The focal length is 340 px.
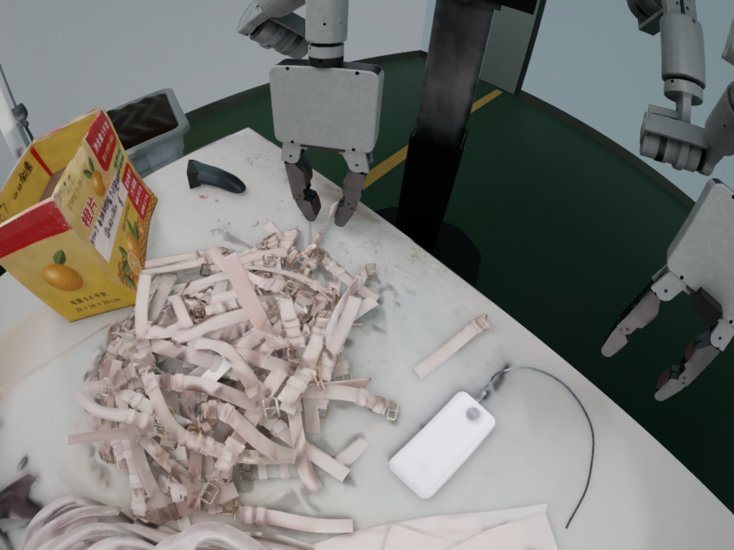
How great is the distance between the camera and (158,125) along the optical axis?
3.803ft

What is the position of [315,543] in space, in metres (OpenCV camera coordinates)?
(-0.063, 0.328, 0.319)

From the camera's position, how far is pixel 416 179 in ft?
2.948

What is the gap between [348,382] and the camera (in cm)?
42.9

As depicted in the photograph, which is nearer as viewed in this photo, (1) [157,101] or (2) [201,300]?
(2) [201,300]

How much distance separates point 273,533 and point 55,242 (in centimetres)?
49.5

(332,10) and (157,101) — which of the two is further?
(157,101)

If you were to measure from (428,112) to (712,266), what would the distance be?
680mm

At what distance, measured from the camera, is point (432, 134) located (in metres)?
0.788

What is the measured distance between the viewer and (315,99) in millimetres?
417

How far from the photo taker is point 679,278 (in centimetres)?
28.3

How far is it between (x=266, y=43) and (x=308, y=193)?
32.8cm

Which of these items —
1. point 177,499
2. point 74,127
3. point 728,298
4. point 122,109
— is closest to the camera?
point 728,298

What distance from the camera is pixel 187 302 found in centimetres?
44.7

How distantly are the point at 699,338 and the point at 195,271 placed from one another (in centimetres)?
80.1

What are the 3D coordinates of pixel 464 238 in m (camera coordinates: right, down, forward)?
(0.396, -0.147, 1.336)

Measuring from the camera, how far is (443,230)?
4.454 ft
